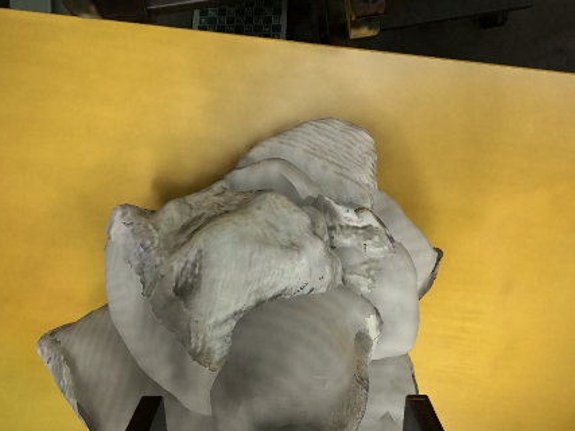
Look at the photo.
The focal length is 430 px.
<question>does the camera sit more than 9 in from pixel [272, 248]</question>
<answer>No</answer>
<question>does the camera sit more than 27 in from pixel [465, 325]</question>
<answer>No</answer>
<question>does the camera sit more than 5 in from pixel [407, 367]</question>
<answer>Yes</answer>
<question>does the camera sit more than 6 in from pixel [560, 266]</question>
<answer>Yes</answer>
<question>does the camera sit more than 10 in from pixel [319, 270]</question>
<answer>No</answer>
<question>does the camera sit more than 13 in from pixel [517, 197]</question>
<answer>No</answer>
